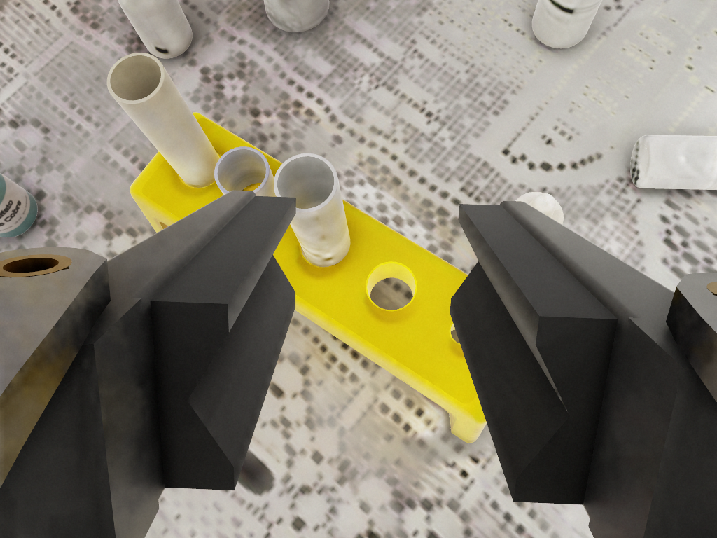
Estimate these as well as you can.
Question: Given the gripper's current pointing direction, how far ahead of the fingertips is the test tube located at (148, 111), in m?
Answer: 0.061 metres

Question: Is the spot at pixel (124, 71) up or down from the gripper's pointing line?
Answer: Up

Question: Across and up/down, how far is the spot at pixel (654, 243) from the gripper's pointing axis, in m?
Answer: Right: 0.118 metres, then down: 0.033 metres

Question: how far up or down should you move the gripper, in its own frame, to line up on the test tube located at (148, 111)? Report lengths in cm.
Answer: Up: 2.4 centimetres

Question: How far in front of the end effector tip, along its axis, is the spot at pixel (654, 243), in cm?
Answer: 13.3 centimetres

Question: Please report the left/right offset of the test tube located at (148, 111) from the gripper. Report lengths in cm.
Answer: Left: 6.3 centimetres

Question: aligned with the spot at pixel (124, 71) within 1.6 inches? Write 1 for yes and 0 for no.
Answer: 0

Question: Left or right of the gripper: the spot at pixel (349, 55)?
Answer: Left

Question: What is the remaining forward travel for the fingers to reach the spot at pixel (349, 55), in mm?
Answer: 191 millimetres

